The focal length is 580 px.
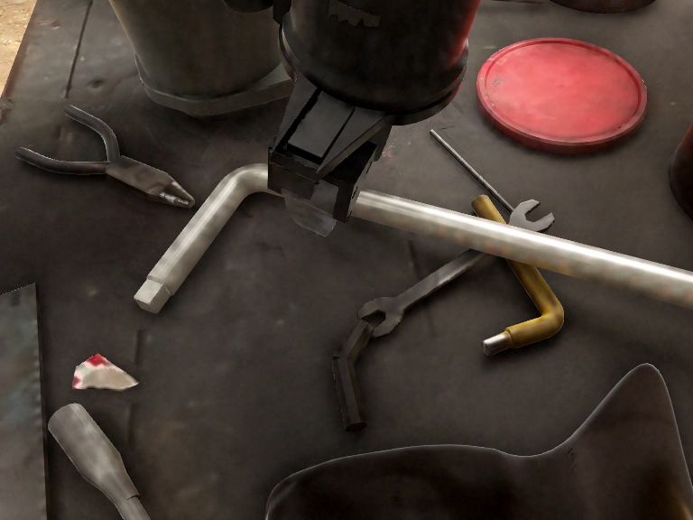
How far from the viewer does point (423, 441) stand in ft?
0.88

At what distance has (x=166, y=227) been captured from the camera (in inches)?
13.71

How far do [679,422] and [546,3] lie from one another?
0.34m

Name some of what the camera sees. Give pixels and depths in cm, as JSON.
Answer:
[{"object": "dark pliers", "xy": [135, 176], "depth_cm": 36.0}, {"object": "red lid", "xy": [533, 95], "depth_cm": 38.7}, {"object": "dark bent metal rod", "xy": [350, 413], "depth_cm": 26.5}, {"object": "open end spanner", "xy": [404, 302], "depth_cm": 30.2}]

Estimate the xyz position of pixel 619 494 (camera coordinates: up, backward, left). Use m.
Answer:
(-0.092, -0.230, -0.108)

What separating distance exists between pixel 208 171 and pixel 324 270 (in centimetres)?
11.0

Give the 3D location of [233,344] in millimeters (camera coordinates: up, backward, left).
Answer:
(-44, -301, 59)

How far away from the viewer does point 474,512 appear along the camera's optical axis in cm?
22.1

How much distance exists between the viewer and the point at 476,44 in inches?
17.12

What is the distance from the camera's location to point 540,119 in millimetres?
373

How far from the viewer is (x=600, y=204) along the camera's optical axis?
0.34 metres

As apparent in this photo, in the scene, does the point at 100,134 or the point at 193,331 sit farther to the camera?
the point at 100,134

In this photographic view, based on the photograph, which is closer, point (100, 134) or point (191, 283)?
point (191, 283)

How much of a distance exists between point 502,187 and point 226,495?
0.754ft

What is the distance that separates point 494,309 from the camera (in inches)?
11.99

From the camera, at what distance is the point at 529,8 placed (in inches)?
18.03

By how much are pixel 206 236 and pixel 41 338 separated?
0.10 meters

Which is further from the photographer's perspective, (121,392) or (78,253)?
(78,253)
